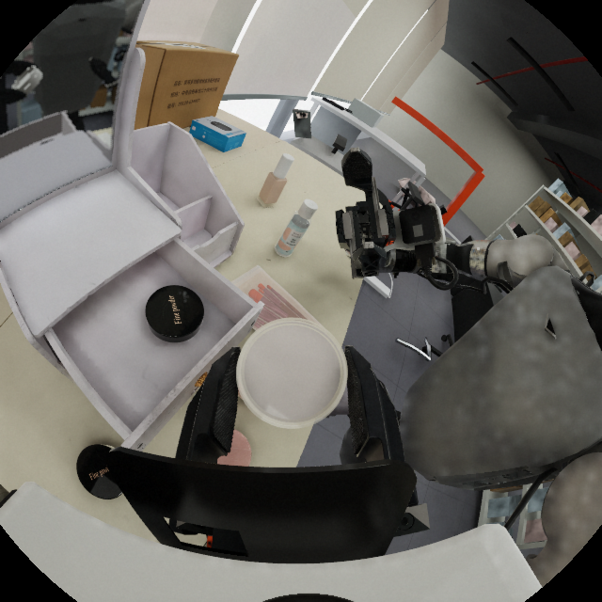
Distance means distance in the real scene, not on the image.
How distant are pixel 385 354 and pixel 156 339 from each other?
4.985 ft

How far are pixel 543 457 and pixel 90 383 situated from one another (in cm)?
34.6

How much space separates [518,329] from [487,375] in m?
0.052

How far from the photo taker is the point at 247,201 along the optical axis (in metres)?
0.460

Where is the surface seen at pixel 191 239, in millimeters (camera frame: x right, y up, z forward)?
(-158, 89, 343)

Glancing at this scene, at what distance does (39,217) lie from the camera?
0.454ft

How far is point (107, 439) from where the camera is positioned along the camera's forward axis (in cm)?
17.7

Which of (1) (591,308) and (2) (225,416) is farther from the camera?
(1) (591,308)

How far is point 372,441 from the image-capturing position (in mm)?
82

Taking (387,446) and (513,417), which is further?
(513,417)

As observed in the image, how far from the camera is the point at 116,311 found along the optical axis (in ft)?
0.604

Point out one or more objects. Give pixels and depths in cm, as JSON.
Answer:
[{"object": "bottle", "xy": [291, 233], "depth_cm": 37.9}]

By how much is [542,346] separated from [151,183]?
526 millimetres

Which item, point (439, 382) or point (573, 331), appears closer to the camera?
point (573, 331)

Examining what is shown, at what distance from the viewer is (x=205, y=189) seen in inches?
12.50

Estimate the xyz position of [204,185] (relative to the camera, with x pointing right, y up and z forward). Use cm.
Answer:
(-13.3, 15.8, 31.4)

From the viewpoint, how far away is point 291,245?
398mm

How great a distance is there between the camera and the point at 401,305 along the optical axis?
1.892 meters
